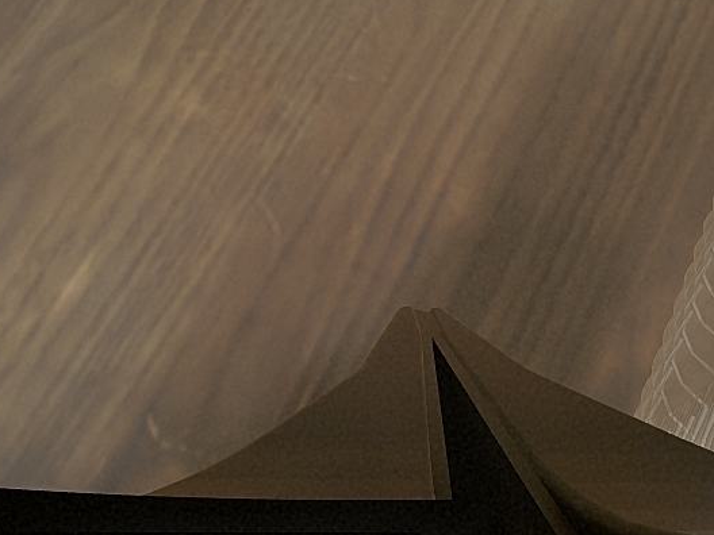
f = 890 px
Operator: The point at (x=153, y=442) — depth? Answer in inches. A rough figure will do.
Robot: roughly 8 inches
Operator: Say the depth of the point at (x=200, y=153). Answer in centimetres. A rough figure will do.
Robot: roughly 23 centimetres
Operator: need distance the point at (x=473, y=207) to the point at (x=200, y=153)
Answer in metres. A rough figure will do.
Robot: roughly 0.07 metres
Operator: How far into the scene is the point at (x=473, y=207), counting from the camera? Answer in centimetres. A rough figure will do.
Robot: roughly 23 centimetres
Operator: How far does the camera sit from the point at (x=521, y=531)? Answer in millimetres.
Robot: roughly 51 millimetres
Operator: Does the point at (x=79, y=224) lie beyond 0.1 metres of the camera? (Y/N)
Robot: Y
